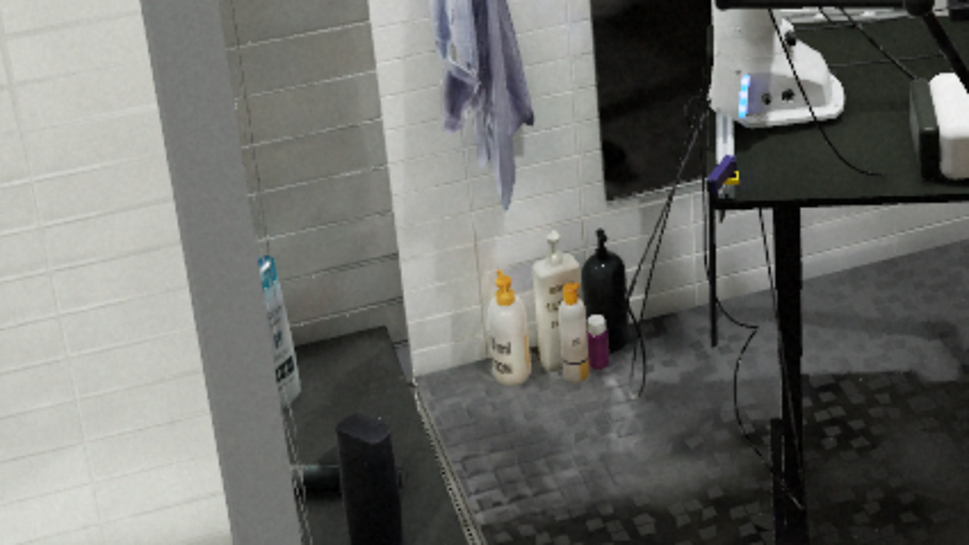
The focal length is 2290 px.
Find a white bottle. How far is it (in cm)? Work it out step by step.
Location: (505, 331)
Edge pixels: (502, 271), (513, 384)
Size in the image = sqrt((513 - 502)^2 + (384 - 271)^2) = 114 px
Real size ≈ 23.6 cm
Depth = focal length * real size / size in the image = 2290 * 23.6 / 114 = 474.1 cm
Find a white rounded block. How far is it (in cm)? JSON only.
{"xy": [958, 144], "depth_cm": 346.1}
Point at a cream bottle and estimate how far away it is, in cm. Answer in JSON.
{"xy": [550, 286], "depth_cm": 454.6}
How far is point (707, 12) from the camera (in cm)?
451.7
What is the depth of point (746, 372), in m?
4.61
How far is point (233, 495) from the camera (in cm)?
222.1
